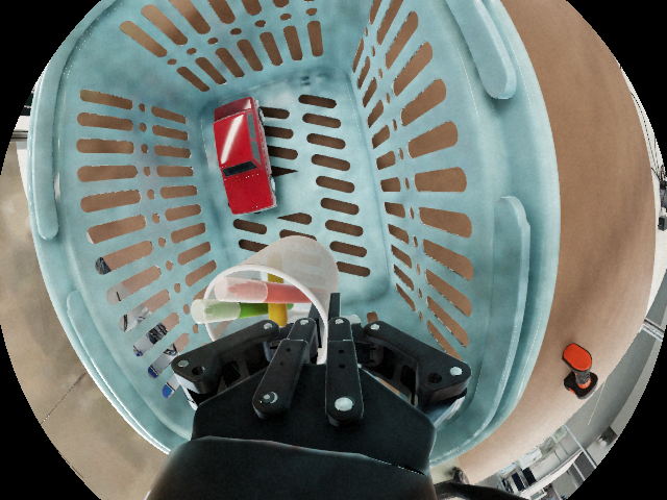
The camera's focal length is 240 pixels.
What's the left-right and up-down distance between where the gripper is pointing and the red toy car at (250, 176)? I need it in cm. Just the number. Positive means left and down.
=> 7.2, -9.4
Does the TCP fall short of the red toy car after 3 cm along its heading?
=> Yes.
